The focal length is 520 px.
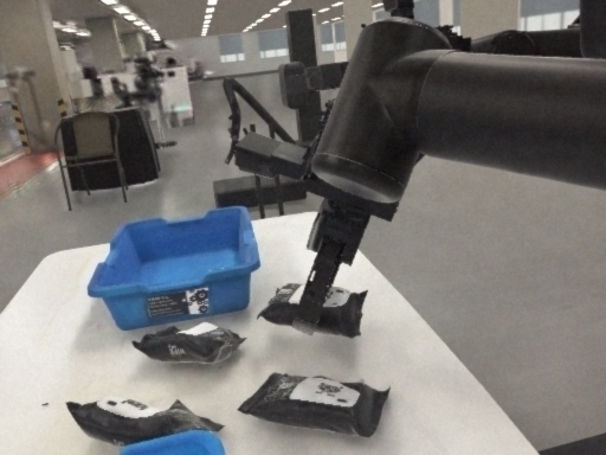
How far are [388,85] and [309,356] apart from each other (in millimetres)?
372

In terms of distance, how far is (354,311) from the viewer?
62.6 cm

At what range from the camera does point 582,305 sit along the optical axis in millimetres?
2149

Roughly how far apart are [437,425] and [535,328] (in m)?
1.722

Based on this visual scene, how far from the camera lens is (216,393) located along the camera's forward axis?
577 millimetres

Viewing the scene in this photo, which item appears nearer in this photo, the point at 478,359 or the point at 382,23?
the point at 382,23

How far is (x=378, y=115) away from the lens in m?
0.365

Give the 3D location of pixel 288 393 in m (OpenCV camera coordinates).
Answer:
(-0.014, 0.162, 0.506)

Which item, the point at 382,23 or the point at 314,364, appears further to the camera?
the point at 314,364

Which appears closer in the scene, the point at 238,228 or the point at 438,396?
the point at 438,396

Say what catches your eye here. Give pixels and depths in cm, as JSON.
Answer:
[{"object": "empty blue bin", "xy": [134, 289], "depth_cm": 68.9}, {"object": "black packet", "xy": [211, 344], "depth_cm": 58.8}]

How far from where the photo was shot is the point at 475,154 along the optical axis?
0.338 metres

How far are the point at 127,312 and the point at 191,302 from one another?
87mm

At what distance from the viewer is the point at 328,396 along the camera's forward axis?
496 mm

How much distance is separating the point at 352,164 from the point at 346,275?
49.4 centimetres

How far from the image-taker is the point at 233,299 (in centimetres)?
73.9

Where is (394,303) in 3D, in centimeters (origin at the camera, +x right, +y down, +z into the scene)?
(12.9, 10.7, 73.0)

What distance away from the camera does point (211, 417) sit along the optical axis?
0.539 meters
